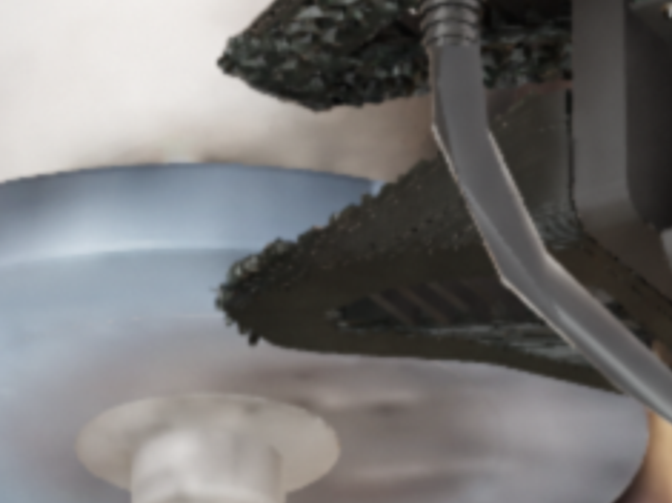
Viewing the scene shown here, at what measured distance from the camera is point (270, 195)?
29.86 inches

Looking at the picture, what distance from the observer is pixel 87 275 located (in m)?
0.761

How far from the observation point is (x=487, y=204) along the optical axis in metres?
0.625

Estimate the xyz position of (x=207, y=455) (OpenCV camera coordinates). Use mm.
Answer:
(-20, 32, 804)

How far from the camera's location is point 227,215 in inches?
29.77

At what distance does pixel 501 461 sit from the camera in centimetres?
82.2

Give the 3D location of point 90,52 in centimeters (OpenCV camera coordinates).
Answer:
(-3.8, -3.0, 79.8)

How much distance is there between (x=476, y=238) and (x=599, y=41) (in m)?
0.031

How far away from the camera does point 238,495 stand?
0.803 meters

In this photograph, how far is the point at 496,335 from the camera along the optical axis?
28.59 inches

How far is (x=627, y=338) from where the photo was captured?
624 mm

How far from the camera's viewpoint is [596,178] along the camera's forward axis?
669mm

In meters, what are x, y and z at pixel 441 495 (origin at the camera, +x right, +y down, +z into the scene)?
(0.017, 0.039, 0.835)
